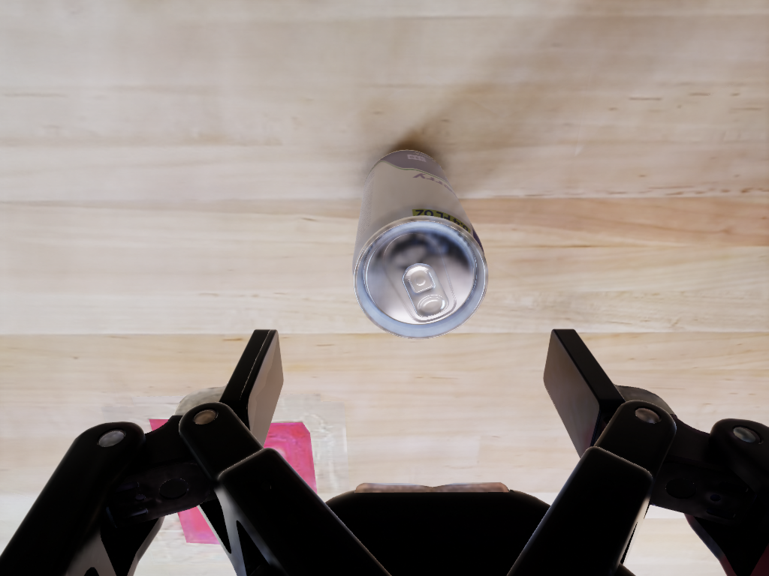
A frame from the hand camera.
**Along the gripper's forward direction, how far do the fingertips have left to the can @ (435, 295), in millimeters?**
20 mm

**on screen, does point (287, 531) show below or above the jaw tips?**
Below

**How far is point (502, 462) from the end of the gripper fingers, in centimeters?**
28.7 cm

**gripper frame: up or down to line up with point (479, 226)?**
Down

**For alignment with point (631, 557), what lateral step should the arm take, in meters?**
Right: 0.232 m

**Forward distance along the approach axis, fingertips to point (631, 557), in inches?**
6.0 in

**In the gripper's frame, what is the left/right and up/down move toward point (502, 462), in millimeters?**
Right: 92 mm and down: 225 mm

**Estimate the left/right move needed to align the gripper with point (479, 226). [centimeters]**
Right: 5.3 cm

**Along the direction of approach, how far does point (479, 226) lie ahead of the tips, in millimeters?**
153 mm

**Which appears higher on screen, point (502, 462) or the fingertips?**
The fingertips

